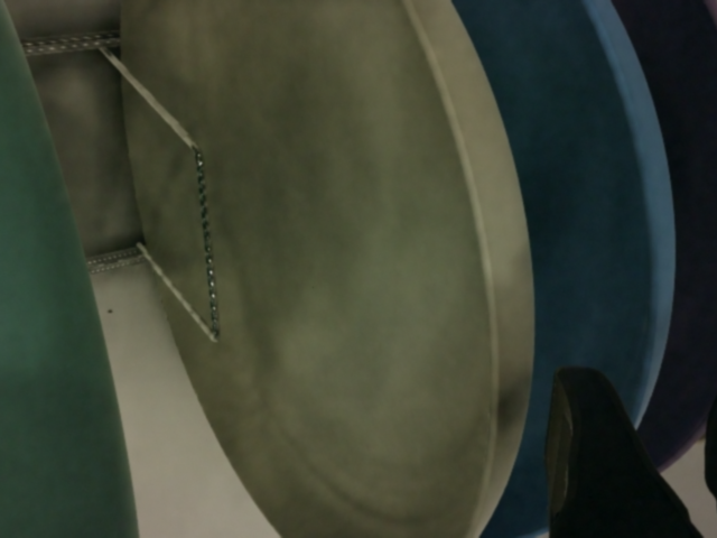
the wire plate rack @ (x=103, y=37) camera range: 242 mm
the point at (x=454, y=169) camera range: 144 mm
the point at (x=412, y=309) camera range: 171 mm
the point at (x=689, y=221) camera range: 173 mm
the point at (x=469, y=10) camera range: 178 mm
